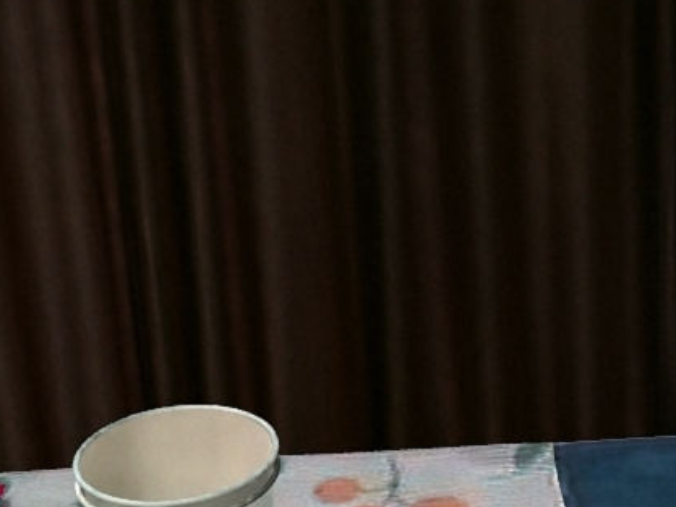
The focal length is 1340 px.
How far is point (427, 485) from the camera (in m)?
0.60
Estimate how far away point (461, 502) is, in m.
0.58
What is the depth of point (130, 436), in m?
0.50
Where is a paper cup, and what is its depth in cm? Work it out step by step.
Pixel: (122, 464)
Opposite edges: (73, 475), (278, 450)
Size in pixels = √((278 − 73)² + (475 − 450)²) = 207 px
Physical size ≈ 7.1 cm
Depth = focal length × physical size / size in pixels = 1340 × 7.1 / 207 = 46.0 cm
